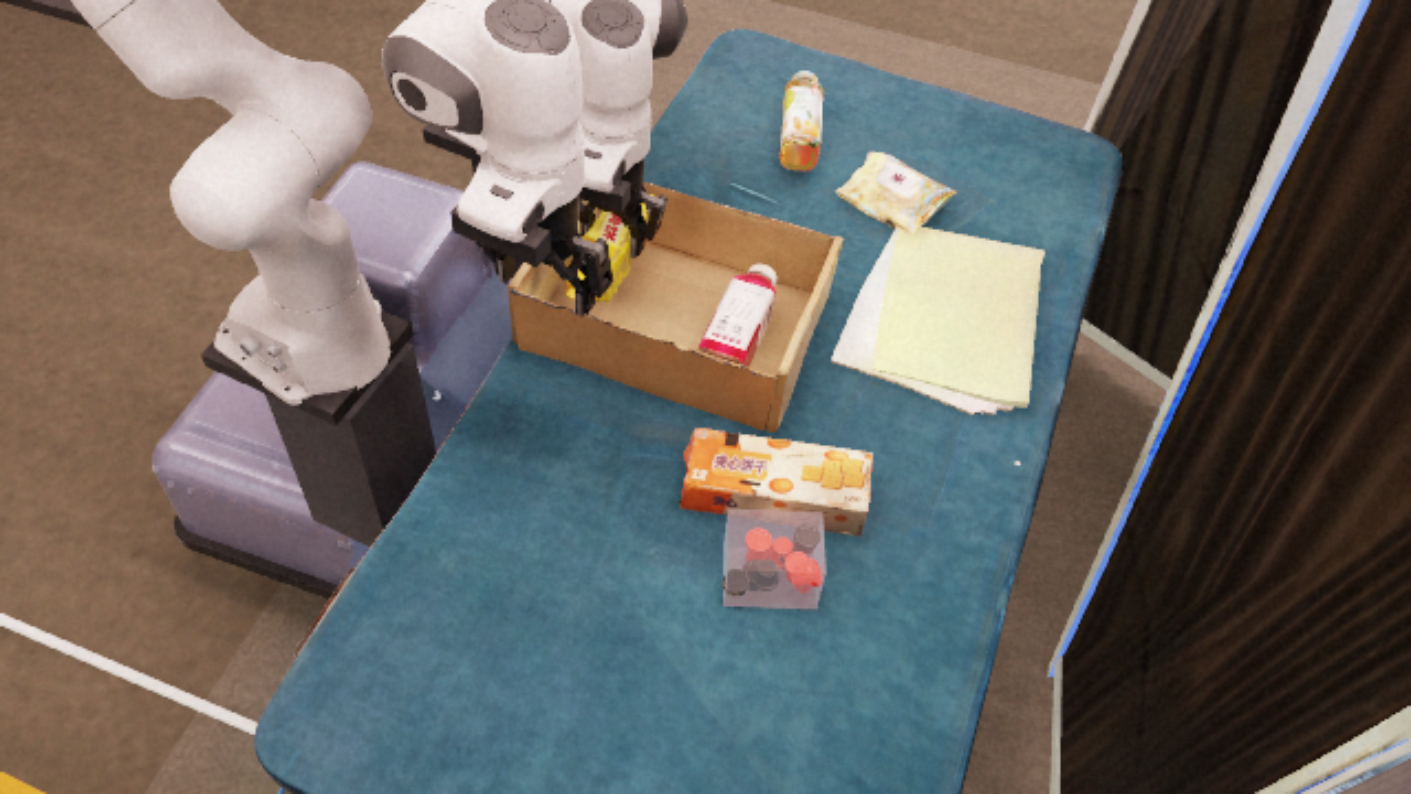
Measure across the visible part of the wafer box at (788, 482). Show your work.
Physical size ≈ 21.8 cm
Edge pixels: (685, 467), (868, 495)
Size in the image = √((868 - 685)² + (495 - 467)²) = 185 px
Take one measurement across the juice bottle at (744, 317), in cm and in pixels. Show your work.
Physical size ≈ 7.0 cm
Edge pixels: (718, 306), (766, 328)
Size in the image = √((766 - 718)² + (328 - 306)²) = 53 px
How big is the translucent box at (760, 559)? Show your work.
Physical size ≈ 11.1 cm
Edge pixels: (723, 559), (824, 559)
Size in the image = 824 - 723 = 101 px
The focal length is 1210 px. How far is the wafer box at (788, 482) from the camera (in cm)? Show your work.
Distance = focal length × physical size / size in the image = 1210 × 21.8 / 185 = 142.6 cm
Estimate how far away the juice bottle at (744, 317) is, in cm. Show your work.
Distance = focal length × physical size / size in the image = 1210 × 7.0 / 53 = 159.8 cm
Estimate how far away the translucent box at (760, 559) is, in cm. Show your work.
Distance = focal length × physical size / size in the image = 1210 × 11.1 / 101 = 133.0 cm
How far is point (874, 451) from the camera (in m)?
1.530
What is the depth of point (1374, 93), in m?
1.103
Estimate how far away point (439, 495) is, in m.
1.455
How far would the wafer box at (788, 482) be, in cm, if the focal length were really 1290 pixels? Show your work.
Distance = focal length × physical size / size in the image = 1290 × 21.8 / 185 = 152.0 cm
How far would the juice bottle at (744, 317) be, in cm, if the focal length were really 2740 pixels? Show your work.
Distance = focal length × physical size / size in the image = 2740 × 7.0 / 53 = 361.9 cm
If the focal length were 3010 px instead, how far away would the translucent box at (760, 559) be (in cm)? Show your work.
Distance = focal length × physical size / size in the image = 3010 × 11.1 / 101 = 330.8 cm
